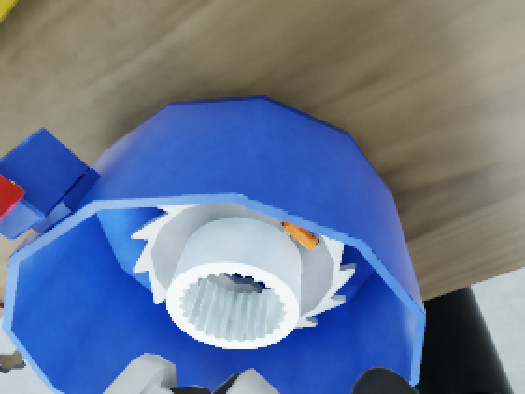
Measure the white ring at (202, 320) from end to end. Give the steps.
True span ≈ 7.3 cm
Edges: (233, 218), (233, 349)
Apparent span = 349 - 218 = 131 px
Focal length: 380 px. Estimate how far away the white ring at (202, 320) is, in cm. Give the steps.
Distance from the camera = focal length × true span / apparent span = 380 × 7.3 / 131 = 21.2 cm
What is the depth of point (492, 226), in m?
0.24
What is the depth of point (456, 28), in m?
0.18
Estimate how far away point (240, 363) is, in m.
0.26
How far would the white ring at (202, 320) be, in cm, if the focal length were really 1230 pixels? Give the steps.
Distance from the camera = focal length × true span / apparent span = 1230 × 7.3 / 131 = 68.5 cm
